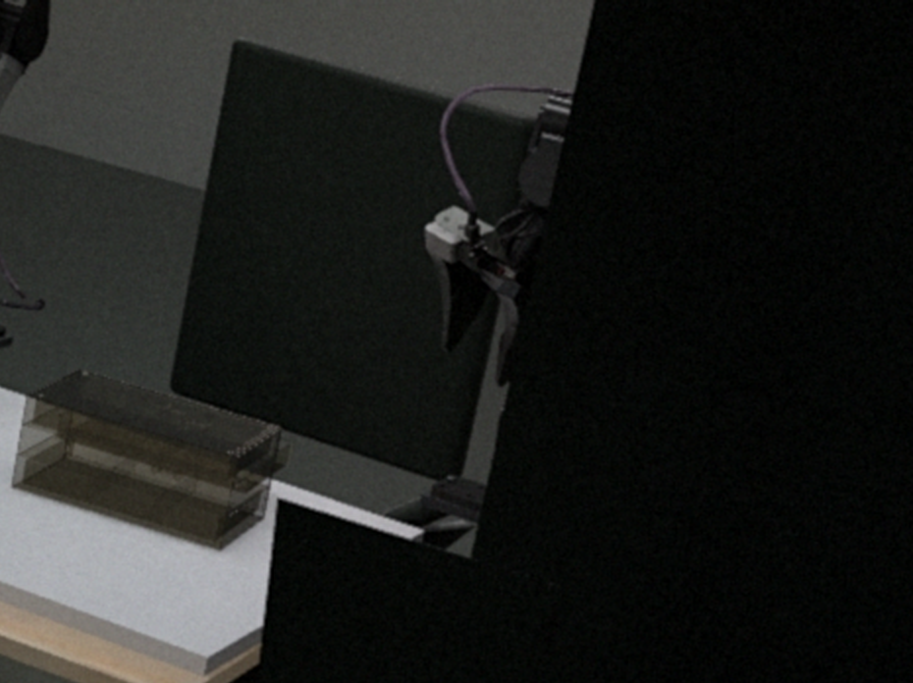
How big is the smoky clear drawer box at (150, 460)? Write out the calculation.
Real size ~ 26.9 cm
Edges: (21, 423), (268, 495)
Apparent size = sqrt((268 - 21)**2 + (495 - 423)**2) = 257 px
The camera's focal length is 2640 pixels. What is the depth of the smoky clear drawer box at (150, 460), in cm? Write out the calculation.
Distance from the camera = focal length * real size / apparent size = 2640 * 26.9 / 257 = 276.3 cm
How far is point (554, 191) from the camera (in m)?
1.70
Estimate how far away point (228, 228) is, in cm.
354.0
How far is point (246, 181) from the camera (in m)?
3.52
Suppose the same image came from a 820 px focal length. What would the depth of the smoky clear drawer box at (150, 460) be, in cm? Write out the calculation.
Distance from the camera = focal length * real size / apparent size = 820 * 26.9 / 257 = 85.8 cm
